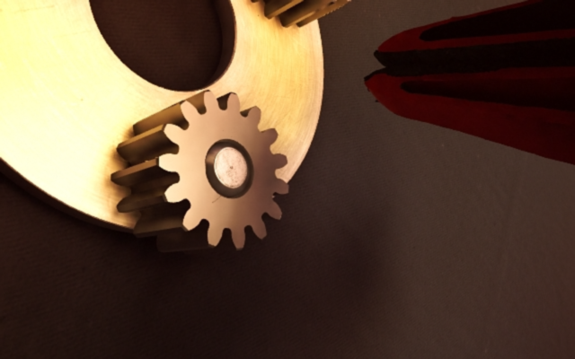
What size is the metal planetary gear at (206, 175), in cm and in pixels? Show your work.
Physical size ≈ 4.2 cm
Edge pixels: (125, 212), (270, 148)
Apparent size = √((270 − 125)² + (212 − 148)²) = 158 px
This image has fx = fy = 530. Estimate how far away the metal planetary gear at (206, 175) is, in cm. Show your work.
Depth = focal length × physical size / apparent size = 530 × 4.2 / 158 = 14.1 cm
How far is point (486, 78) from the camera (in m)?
0.116
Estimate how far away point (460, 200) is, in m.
0.281
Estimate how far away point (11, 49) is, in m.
0.129
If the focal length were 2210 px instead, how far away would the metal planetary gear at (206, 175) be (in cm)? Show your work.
Depth = focal length × physical size / apparent size = 2210 × 4.2 / 158 = 58.7 cm
